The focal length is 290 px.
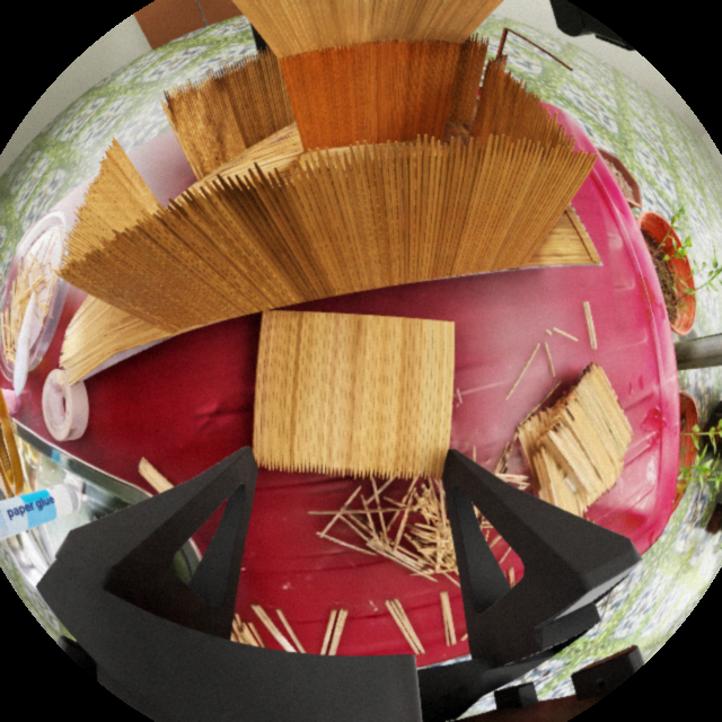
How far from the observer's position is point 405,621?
114 millimetres

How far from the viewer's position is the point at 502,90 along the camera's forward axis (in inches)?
2.43

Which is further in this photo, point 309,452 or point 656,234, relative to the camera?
point 656,234

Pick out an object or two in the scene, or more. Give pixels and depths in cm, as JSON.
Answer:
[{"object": "light brown wooden panel", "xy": [329, 390], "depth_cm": 10.8}, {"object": "orange-brown plant pot", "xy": [680, 305], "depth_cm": 45.5}, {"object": "tape roll", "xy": [78, 412], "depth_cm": 11.2}]

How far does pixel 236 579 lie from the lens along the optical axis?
7.3 cm

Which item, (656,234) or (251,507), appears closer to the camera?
(251,507)

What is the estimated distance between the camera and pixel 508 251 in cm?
9.1

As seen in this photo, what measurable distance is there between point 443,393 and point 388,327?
34 mm

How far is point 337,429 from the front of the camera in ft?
0.349

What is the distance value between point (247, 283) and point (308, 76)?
0.325 feet

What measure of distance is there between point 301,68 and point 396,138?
0.216 feet

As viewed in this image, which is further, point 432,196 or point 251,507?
point 251,507

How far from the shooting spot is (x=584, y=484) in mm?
105

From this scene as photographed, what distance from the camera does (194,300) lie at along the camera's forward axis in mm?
88

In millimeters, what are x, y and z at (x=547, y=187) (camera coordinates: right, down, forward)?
(52, -48, 57)

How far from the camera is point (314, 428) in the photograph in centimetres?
10.6

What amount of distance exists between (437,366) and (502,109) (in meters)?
0.107

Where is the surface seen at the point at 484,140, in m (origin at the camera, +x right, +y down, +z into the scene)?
(0.053, -0.095, 0.090)
